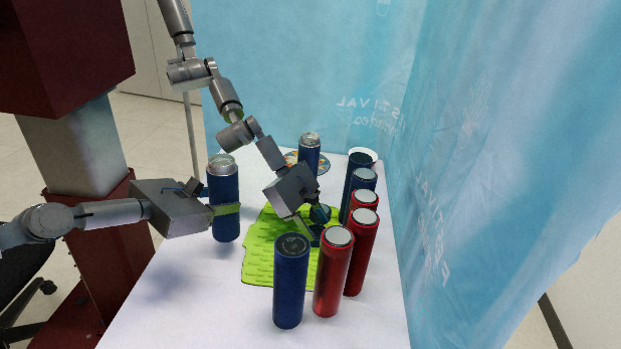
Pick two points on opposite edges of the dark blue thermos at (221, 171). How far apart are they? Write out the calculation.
Physical size ≈ 10.6 cm
Edge pixels: (220, 153), (224, 203)
Size in the image = √((224 - 220)² + (203 - 153)²) = 50 px
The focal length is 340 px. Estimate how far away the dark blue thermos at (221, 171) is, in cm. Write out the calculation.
Depth = focal length · physical size / size in the image = 340 · 10.6 / 50 = 72.1 cm
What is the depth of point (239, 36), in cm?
106.7
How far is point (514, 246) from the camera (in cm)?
43.4
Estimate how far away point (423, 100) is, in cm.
92.1
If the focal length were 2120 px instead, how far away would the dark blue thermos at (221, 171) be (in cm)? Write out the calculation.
Depth = focal length · physical size / size in the image = 2120 · 10.6 / 50 = 449.4 cm
